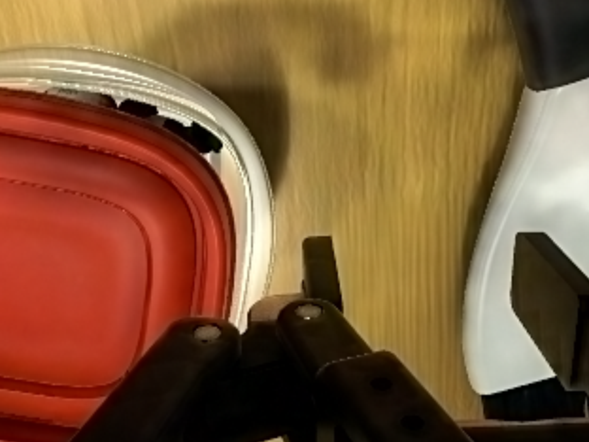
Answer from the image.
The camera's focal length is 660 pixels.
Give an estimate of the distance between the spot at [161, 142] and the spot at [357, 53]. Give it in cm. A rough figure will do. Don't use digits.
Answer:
eleven centimetres
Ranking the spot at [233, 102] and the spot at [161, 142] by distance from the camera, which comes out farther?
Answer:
the spot at [233, 102]
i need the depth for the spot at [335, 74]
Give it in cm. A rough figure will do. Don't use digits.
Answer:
twenty-six centimetres
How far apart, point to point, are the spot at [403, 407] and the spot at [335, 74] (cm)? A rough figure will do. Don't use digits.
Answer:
nineteen centimetres
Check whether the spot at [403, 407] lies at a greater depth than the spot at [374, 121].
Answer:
nope
